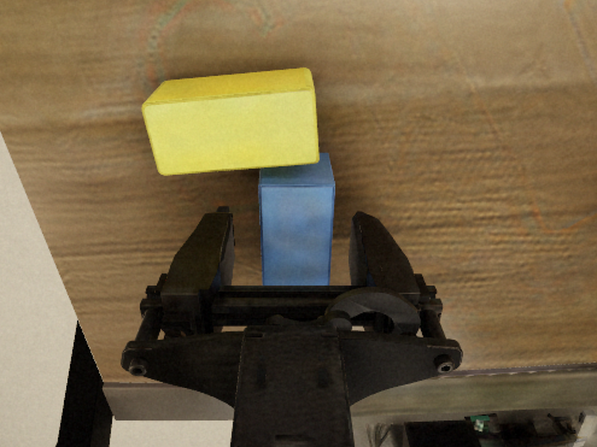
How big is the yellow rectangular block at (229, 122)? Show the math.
Physical size ≈ 6.0 cm
Edge pixels: (147, 130), (315, 114)
Size in the image = √((315 - 147)² + (130 - 114)²) = 169 px
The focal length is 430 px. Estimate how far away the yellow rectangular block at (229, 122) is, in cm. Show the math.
Depth = focal length · physical size / size in the image = 430 · 6.0 / 169 = 15.3 cm
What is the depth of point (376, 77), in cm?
17.5
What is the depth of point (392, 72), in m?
0.175
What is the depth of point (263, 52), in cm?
17.0
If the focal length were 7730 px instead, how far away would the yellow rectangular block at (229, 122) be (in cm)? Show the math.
Depth = focal length · physical size / size in the image = 7730 · 6.0 / 169 = 274.4 cm
